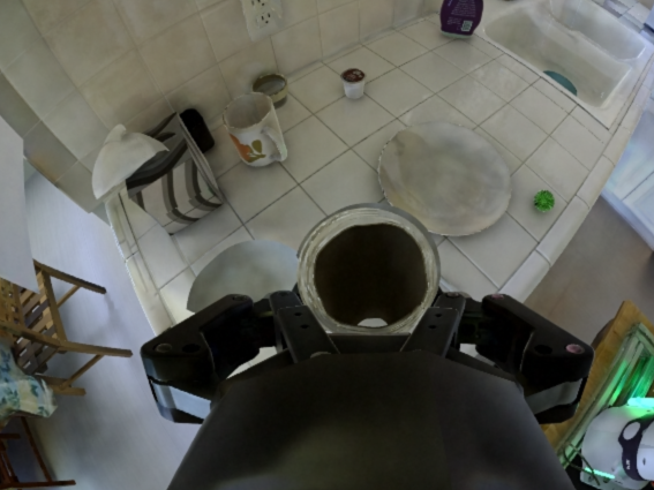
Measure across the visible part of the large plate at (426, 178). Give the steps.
Real span ~ 21.6 cm
Edge pixels: (391, 139), (501, 215)
Span in pixels = sqrt((501 - 391)**2 + (215 - 139)**2) = 134 px
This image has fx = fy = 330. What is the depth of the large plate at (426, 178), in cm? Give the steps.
Distance = focal length * real span / span in pixels = 330 * 21.6 / 134 = 53.2 cm
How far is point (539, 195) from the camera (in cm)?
49.2
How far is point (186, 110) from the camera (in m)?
0.53
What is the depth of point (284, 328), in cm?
9.7
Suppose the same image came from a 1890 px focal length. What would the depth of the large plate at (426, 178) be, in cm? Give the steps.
Distance = focal length * real span / span in pixels = 1890 * 21.6 / 134 = 304.7 cm
